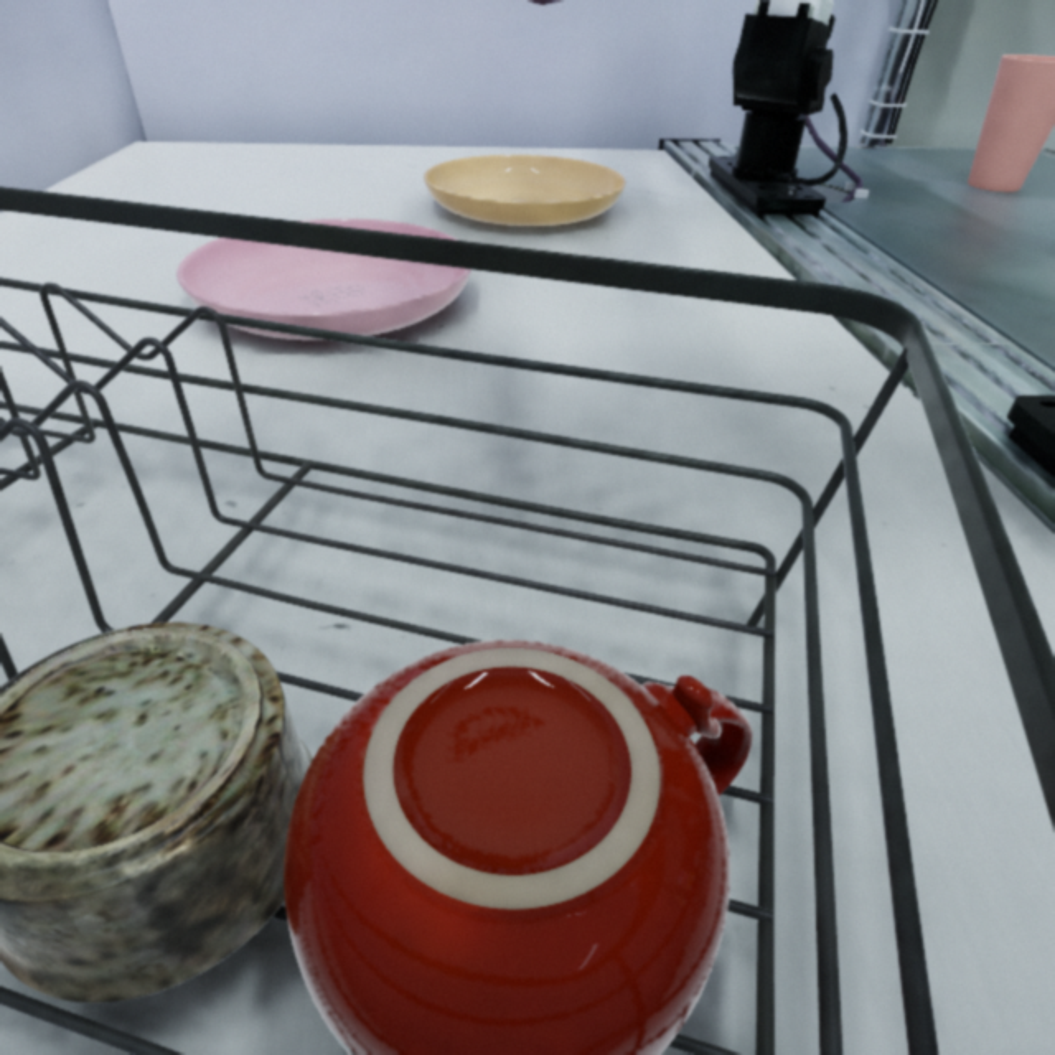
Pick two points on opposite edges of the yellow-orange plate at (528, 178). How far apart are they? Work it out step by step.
Actual size ~ 18.2 cm
Edges: (428, 190), (622, 190)
Size in the image = 622 - 428 = 194 px
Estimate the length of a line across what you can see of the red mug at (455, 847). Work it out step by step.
Actual size ~ 7.6 cm
Edges: (285, 847), (730, 847)
Size in the image = 730 - 285 = 445 px
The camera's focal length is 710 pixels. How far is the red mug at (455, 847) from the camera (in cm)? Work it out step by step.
Depth = focal length * actual size / size in the image = 710 * 7.6 / 445 = 12.1 cm
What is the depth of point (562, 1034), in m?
0.100
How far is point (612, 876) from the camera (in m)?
0.107
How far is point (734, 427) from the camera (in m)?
0.386
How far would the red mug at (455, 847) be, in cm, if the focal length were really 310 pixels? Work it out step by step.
Depth = focal length * actual size / size in the image = 310 * 7.6 / 445 = 5.3 cm
